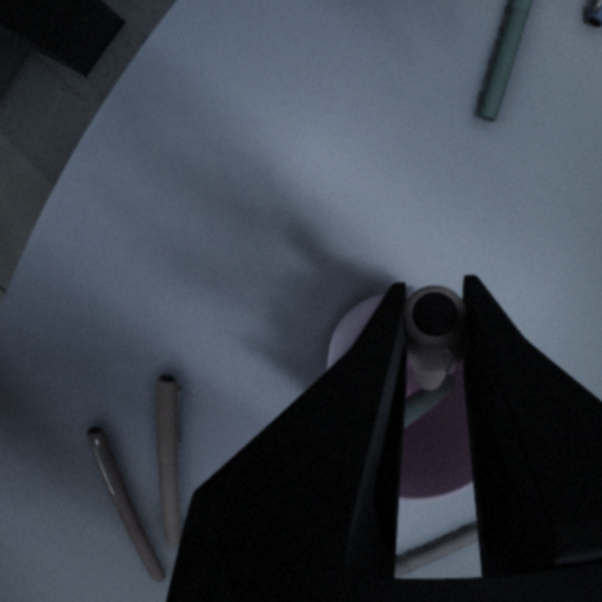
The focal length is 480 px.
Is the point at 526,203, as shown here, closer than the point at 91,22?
Yes

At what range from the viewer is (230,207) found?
11.20 inches

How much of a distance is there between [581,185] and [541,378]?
10.41 inches

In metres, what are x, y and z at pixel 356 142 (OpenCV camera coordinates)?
(0.031, -0.094, 0.271)

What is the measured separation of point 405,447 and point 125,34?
2.663ft

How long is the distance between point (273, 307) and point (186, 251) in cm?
6.3

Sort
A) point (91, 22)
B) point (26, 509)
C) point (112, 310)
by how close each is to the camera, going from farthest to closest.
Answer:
1. point (91, 22)
2. point (26, 509)
3. point (112, 310)

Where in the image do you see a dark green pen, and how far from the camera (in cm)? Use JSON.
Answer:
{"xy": [500, 60], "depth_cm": 24.1}

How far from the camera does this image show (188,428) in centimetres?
31.8

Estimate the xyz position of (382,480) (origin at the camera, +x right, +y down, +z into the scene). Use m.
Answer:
(0.015, 0.039, 0.098)

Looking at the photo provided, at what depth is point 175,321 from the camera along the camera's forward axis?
0.302m

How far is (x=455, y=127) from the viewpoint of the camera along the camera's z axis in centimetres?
26.4

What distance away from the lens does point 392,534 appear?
0.093 meters

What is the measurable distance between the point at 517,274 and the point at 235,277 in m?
0.177

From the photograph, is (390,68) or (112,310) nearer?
(390,68)

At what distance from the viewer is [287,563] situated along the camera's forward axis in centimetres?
4.6

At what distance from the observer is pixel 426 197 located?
10.81 inches

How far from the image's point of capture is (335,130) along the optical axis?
0.886 feet
